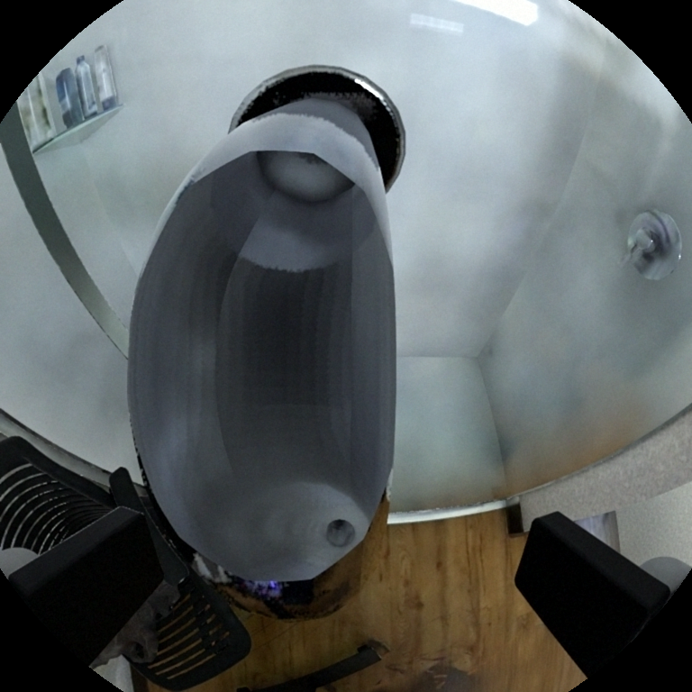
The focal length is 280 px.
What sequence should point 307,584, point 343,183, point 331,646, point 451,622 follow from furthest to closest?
point 451,622 → point 331,646 → point 343,183 → point 307,584

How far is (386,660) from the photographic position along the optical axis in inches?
22.17

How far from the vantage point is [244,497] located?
0.104ft

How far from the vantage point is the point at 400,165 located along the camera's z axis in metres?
0.040

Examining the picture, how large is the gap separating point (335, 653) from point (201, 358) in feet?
4.096

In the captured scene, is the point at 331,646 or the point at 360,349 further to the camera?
the point at 331,646

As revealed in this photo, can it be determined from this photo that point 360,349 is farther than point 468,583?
No

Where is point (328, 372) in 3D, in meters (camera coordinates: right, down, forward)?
(-0.002, 0.003, 0.028)

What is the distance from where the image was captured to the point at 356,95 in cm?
3.0

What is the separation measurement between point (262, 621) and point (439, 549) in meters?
0.730

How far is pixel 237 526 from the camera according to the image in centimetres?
3.1

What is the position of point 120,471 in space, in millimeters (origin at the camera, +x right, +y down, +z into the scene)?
(-412, 229, 365)

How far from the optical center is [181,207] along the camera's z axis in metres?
0.020

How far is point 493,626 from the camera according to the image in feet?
1.998

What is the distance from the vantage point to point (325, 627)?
66.0cm

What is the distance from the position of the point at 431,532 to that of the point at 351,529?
99.3 centimetres
